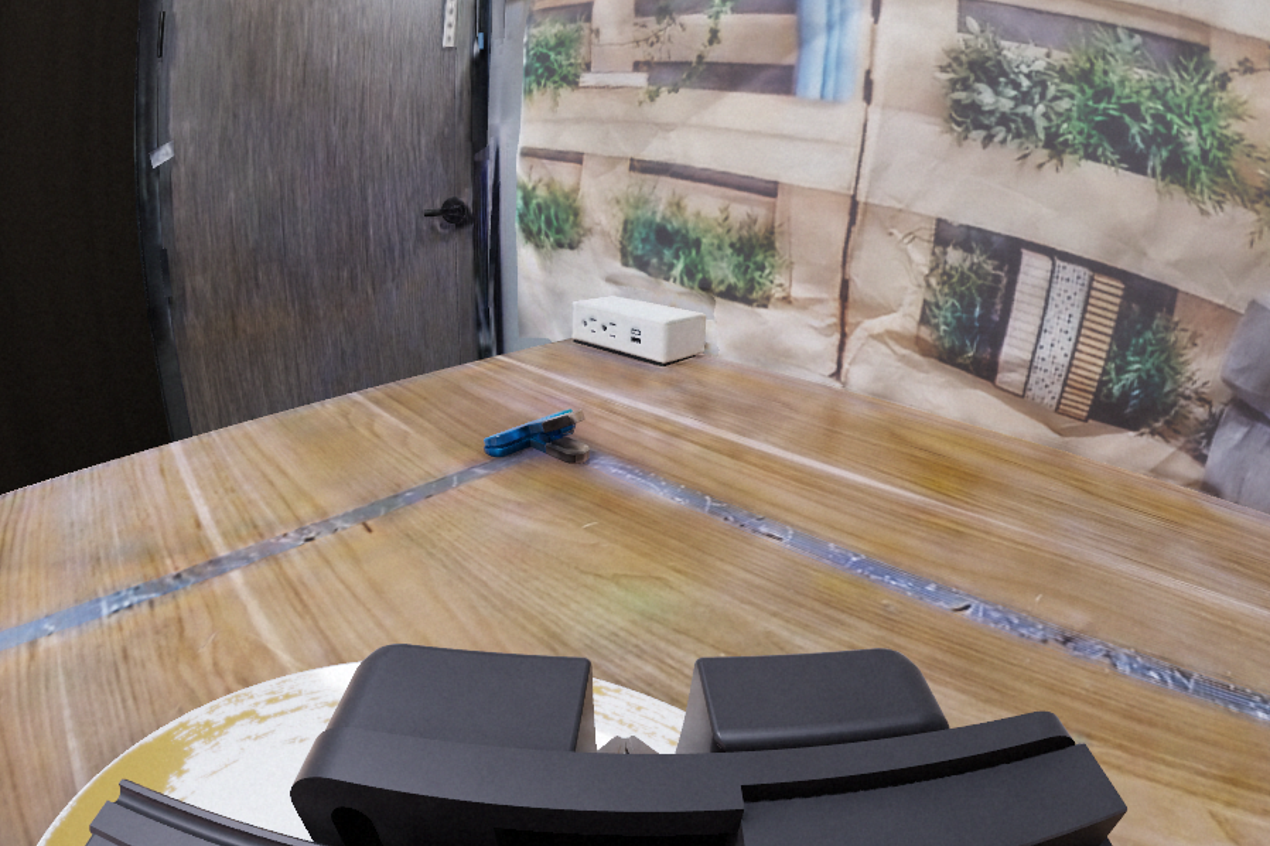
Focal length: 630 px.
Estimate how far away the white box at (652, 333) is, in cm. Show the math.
Physical size: about 15.2 cm
Edge pixels: (573, 317), (704, 344)
Size in the image = sqrt((704 - 573)^2 + (344 - 317)^2) = 134 px
Depth = focal length * physical size / size in the image = 630 * 15.2 / 134 = 71.5 cm
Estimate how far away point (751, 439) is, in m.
0.468
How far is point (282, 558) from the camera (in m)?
0.303
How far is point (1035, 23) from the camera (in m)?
0.356
